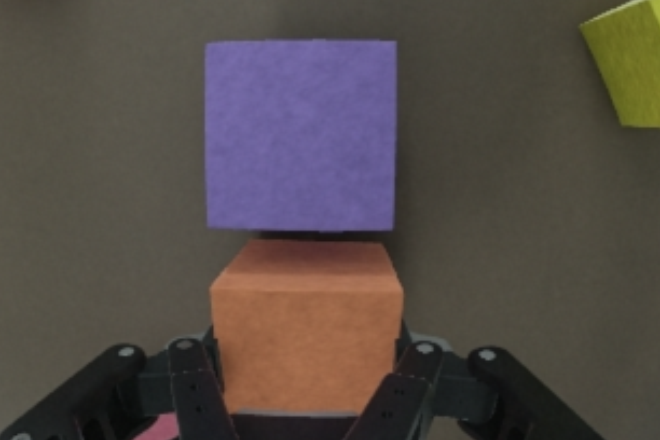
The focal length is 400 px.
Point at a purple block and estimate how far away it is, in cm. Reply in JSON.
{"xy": [322, 126], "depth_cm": 12.1}
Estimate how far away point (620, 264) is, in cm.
19.4
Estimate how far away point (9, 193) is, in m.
0.19
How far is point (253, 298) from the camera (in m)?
0.12
